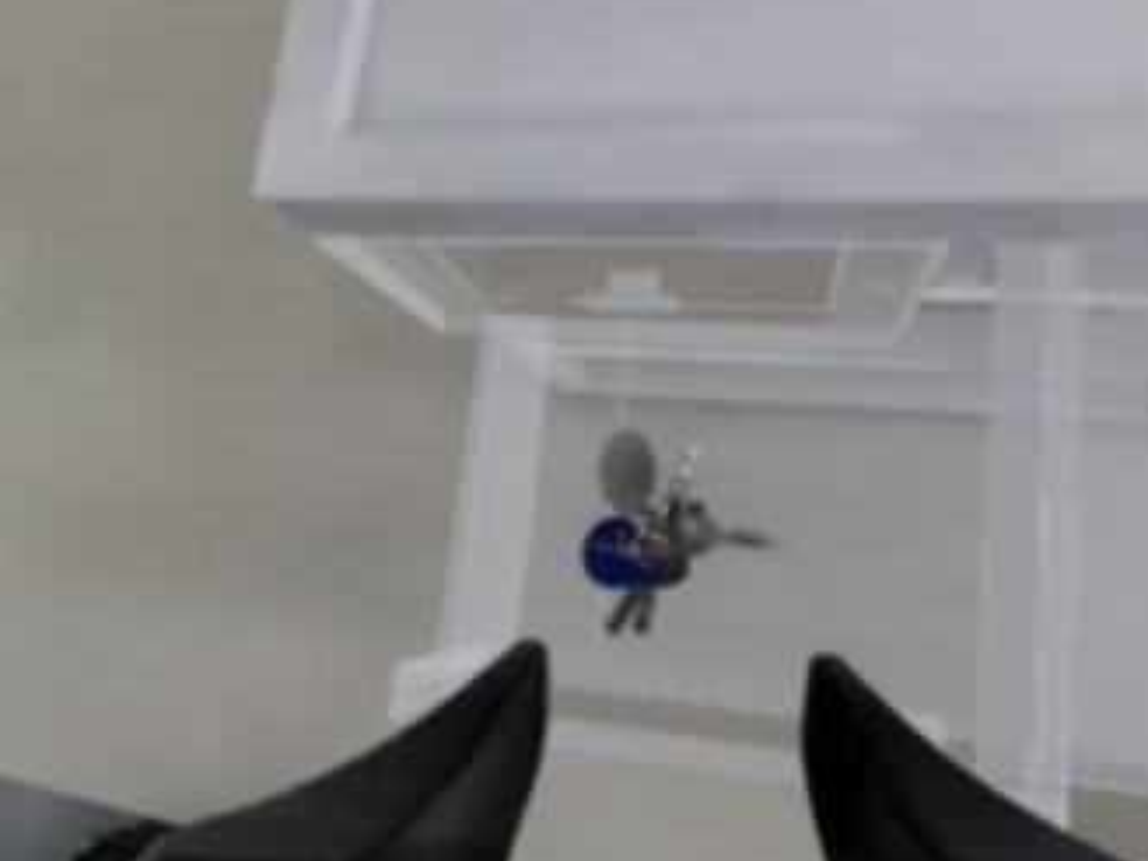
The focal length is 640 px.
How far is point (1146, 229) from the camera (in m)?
0.135
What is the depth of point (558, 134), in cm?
14.8
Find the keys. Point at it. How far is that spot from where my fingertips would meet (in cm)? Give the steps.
Where the fingertips would meet: pixel (676, 688), depth ≈ 12.4 cm
Keys: pixel (652, 540), depth ≈ 26.6 cm
Ahead = object depth - fingertip depth = 26.6 - 12.4 = 14.2 cm
Right of the fingertips ≈ -0.8 cm
Down from the fingertips ≈ -1.5 cm
Total distance = √(ahead² + right² + down²) = √(14.2² + (-0.8)² + (-1.5)²) = 14.3 cm
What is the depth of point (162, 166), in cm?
47.1
